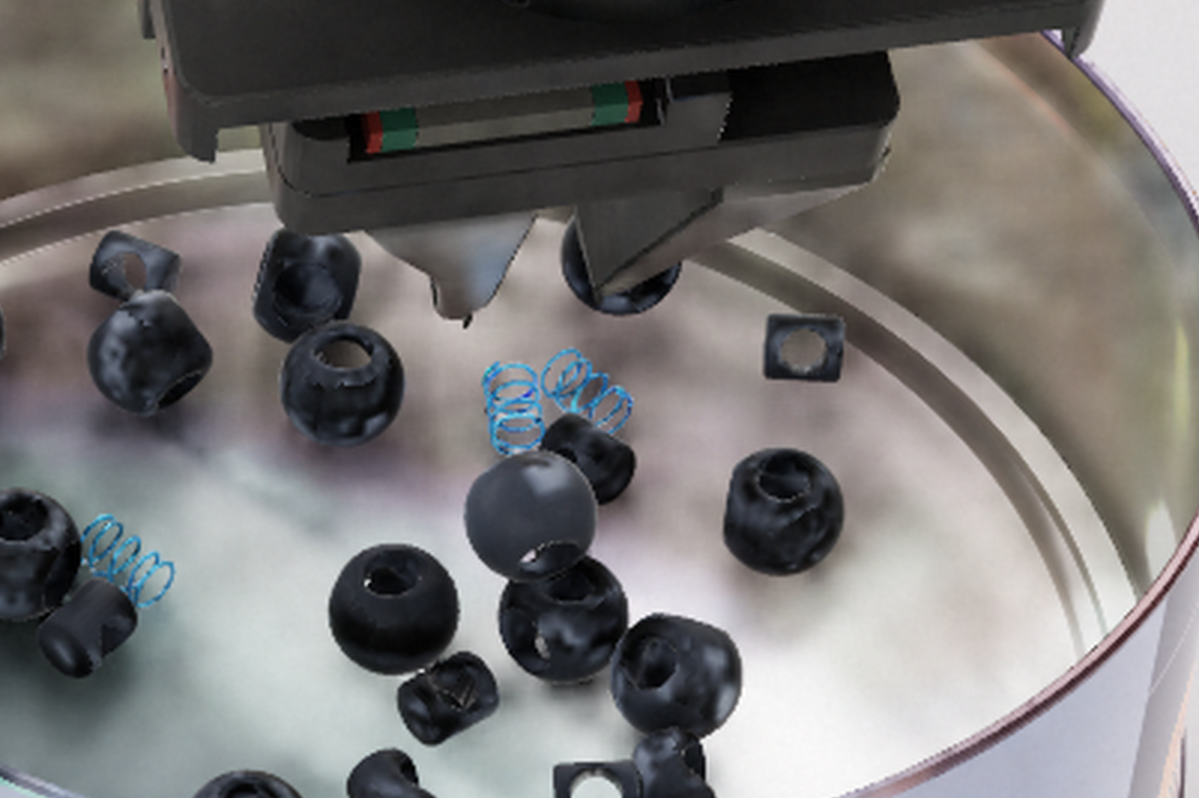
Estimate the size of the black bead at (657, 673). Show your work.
True size ≈ 1.5 cm
Opposite edges: (610, 669), (744, 682)
Size in pixels = √((744 − 610)² + (682 − 669)²) = 135 px
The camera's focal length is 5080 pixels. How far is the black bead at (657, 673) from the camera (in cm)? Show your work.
Distance = focal length × true size / size in pixels = 5080 × 1.5 / 135 = 56.4 cm
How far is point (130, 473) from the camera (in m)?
0.618
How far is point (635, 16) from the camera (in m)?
0.527
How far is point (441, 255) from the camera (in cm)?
57.0
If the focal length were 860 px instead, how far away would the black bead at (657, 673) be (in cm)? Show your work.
Distance = focal length × true size / size in pixels = 860 × 1.5 / 135 = 9.6 cm
